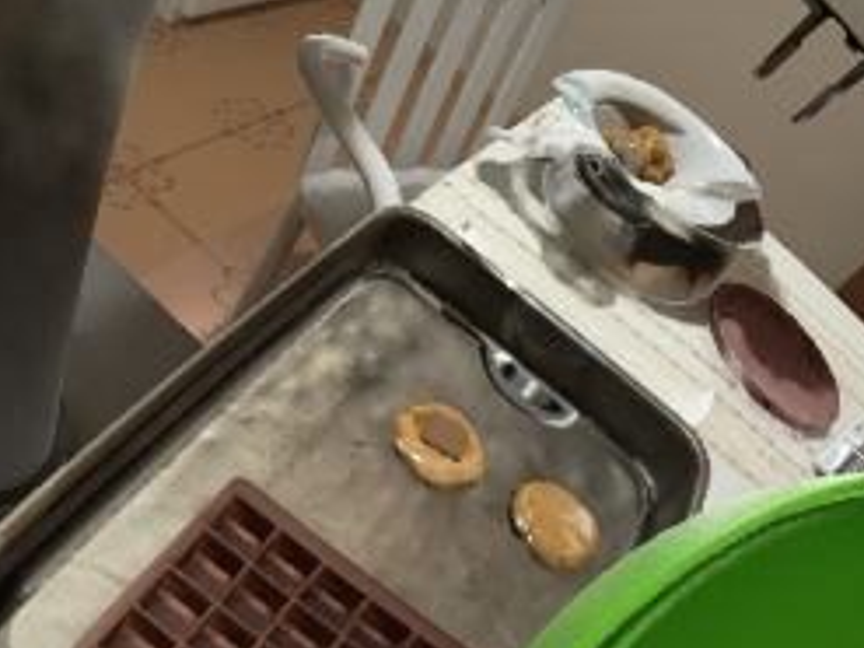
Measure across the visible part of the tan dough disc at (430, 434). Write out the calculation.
Real size ≈ 6.1 cm
Opposite edges: (405, 409), (475, 479)
Size in the image = √((475 − 405)² + (479 − 409)²) = 99 px
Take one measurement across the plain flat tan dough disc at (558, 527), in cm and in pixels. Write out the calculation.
Real size ≈ 6.3 cm
Opposite edges: (521, 490), (591, 560)
Size in the image = √((591 − 521)² + (560 − 490)²) = 99 px
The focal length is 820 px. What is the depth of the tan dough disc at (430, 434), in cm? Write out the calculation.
Depth = focal length × real size / size in the image = 820 × 6.1 / 99 = 50.5 cm
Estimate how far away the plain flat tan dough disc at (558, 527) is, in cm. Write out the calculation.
Depth = focal length × real size / size in the image = 820 × 6.3 / 99 = 52.2 cm
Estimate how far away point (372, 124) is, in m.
1.14
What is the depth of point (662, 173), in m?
0.80
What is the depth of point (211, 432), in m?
0.44
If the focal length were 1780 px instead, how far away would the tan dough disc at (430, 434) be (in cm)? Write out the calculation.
Depth = focal length × real size / size in the image = 1780 × 6.1 / 99 = 109.7 cm
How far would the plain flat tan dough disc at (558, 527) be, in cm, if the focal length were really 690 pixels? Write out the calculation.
Depth = focal length × real size / size in the image = 690 × 6.3 / 99 = 43.9 cm
